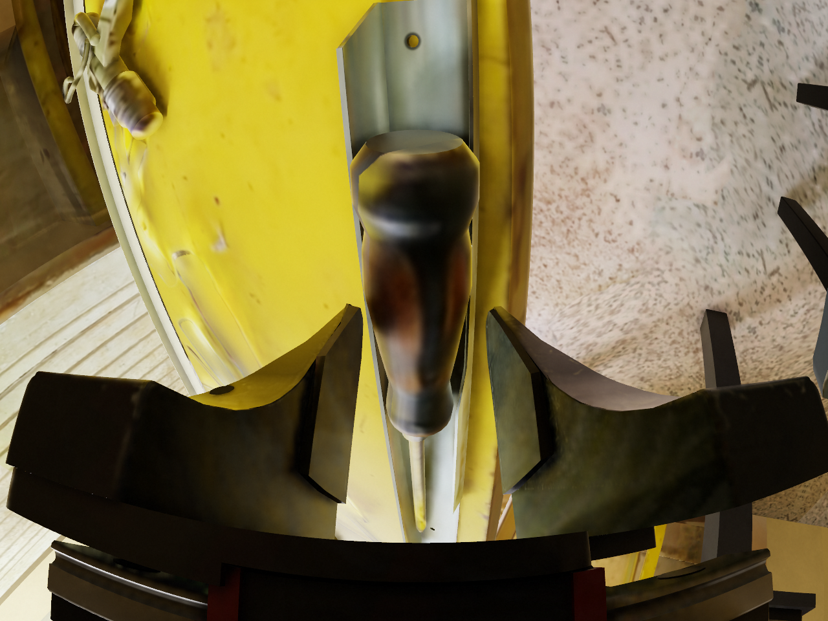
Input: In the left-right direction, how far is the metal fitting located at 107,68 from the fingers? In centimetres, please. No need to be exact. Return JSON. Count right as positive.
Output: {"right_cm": -19}
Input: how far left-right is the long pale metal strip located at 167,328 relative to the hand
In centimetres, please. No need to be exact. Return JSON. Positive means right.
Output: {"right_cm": -25}
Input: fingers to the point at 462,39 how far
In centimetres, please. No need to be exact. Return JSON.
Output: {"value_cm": 9}
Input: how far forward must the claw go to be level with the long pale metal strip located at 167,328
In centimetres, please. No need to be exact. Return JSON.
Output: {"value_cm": 10}
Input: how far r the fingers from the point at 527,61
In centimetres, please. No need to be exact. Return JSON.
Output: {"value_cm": 9}
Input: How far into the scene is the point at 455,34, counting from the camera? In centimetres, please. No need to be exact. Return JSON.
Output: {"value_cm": 10}
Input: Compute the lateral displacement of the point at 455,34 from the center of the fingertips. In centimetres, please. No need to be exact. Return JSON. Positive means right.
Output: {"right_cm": 1}
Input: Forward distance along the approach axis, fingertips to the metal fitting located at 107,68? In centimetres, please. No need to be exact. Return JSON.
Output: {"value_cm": 14}
